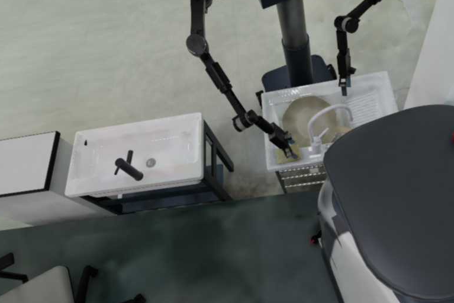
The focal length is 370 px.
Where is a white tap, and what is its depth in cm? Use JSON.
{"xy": [317, 145], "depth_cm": 177.9}
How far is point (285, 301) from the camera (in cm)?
203.2
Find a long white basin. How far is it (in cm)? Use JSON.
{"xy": [128, 156], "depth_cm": 189.3}
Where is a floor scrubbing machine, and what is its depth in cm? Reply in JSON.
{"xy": [388, 208], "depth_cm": 115.4}
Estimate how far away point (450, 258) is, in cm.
106.1
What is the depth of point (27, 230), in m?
2.496
